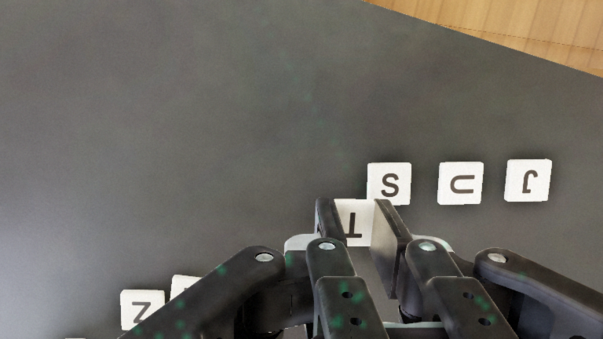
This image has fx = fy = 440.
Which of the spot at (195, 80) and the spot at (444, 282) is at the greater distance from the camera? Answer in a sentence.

The more distant is the spot at (195, 80).

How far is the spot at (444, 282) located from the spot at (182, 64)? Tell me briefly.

5.3 inches or so.

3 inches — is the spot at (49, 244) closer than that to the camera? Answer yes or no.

No

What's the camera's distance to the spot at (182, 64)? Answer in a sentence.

Its depth is about 7.2 inches.

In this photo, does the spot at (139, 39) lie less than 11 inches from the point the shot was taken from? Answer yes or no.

Yes

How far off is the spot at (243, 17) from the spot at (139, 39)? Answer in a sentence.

I'd say 1.7 inches.

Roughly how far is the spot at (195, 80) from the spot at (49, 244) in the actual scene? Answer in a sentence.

They're about 3.9 inches apart.

